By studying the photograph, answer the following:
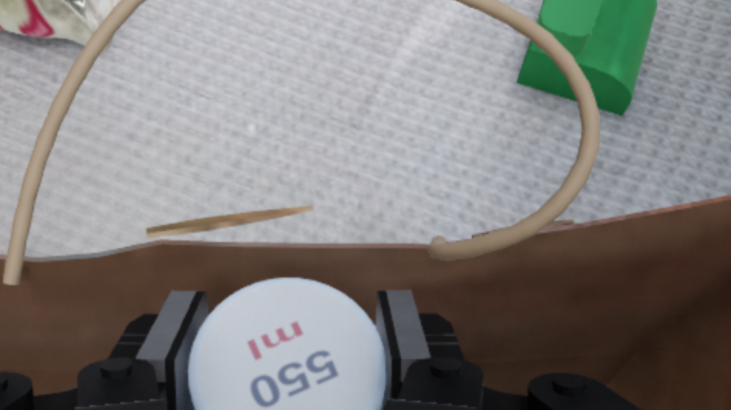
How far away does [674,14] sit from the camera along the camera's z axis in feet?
1.865

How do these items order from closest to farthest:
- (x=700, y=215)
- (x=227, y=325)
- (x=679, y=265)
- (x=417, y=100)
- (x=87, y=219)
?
(x=227, y=325)
(x=700, y=215)
(x=679, y=265)
(x=87, y=219)
(x=417, y=100)

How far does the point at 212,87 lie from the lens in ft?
1.753

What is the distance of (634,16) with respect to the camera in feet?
1.731

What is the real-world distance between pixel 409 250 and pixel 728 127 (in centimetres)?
38.8

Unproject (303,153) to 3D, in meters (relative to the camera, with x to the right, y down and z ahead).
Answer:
(-0.033, -0.027, 0.522)

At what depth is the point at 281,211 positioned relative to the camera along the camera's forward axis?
20.5 cm

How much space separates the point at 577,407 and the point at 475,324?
0.434ft

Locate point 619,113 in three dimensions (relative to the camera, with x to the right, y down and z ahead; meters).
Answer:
(0.136, -0.049, 0.539)

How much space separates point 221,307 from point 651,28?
1.452ft

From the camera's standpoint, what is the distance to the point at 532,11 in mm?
564

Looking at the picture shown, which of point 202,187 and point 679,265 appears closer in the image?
point 679,265

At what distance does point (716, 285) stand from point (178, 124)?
324 mm

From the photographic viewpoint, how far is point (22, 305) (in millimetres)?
229

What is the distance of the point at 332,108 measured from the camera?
1.749 ft

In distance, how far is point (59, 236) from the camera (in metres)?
0.496

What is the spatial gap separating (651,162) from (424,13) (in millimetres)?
148

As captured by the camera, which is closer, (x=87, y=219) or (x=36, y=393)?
(x=36, y=393)

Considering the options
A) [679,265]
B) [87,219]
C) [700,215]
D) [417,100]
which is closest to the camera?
[700,215]

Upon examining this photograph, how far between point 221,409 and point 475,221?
352 millimetres

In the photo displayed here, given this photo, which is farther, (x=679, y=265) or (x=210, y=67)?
(x=210, y=67)

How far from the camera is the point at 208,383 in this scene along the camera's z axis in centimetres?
17.3

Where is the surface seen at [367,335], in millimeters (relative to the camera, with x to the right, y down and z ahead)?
(0, 24, 179)
